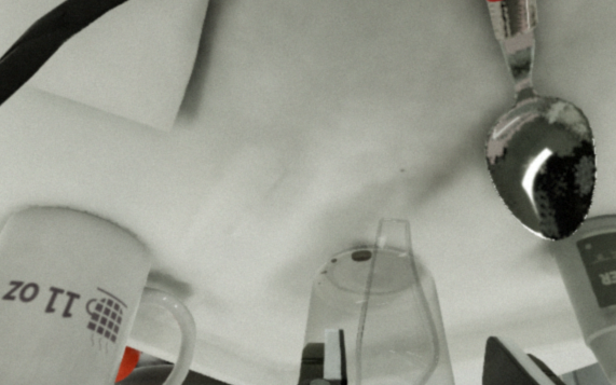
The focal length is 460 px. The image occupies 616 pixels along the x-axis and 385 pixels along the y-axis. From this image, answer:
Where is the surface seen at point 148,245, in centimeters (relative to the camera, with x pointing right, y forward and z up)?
(-9.2, 26.4, -3.1)

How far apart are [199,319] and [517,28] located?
28.7 centimetres

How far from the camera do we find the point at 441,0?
14.4cm

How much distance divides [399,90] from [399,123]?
16mm

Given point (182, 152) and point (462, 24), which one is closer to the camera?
point (462, 24)

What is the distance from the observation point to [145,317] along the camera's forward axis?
329mm

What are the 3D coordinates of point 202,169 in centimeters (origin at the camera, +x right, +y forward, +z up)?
(-4.8, 21.1, 1.0)

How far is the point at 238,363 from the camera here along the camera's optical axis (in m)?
0.38

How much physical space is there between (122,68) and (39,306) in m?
0.12

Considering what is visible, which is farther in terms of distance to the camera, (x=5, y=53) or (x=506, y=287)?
(x=506, y=287)

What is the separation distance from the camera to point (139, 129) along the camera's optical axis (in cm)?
19.4

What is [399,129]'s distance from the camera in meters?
0.18

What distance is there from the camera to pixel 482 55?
157 millimetres

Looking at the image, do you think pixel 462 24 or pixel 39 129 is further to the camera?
pixel 39 129

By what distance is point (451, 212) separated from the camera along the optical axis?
8.78 inches

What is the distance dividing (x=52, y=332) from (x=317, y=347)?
13.1 cm

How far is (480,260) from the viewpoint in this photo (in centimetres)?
25.3
